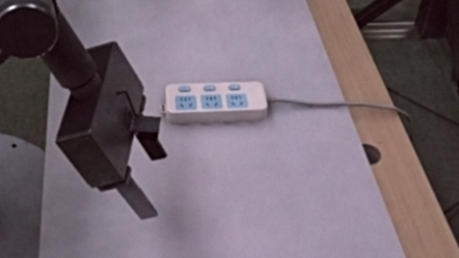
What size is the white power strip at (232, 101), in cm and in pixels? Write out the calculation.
Physical span: about 19.1 cm
Edges: (161, 104), (276, 100)
Apparent span = sqrt((276 - 161)^2 + (104 - 100)^2) = 115 px
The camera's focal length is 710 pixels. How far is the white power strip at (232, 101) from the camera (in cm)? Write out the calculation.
Depth = focal length * physical span / apparent span = 710 * 19.1 / 115 = 117.9 cm
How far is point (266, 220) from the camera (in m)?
1.015
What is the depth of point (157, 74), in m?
1.226
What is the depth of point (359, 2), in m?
2.576
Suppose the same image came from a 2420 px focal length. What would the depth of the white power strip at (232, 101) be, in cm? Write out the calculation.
Depth = focal length * physical span / apparent span = 2420 * 19.1 / 115 = 401.9 cm
